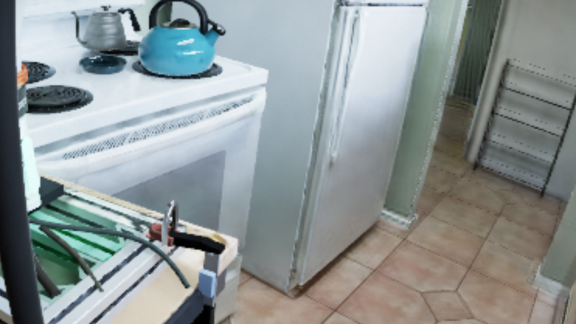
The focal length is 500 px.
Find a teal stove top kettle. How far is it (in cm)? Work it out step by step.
Pixel: (187, 44)
Edges: (166, 74), (197, 0)
Span in the image = √((197 - 166)² + (74 - 0)²) = 80 px
True span ≈ 19.7 cm
Depth = focal length × true span / span in the image = 500 × 19.7 / 80 = 123.1 cm
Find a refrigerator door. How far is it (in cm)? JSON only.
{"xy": [340, 196], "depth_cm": 182.9}
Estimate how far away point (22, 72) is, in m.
0.558
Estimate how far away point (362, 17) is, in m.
1.384
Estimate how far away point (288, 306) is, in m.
1.859
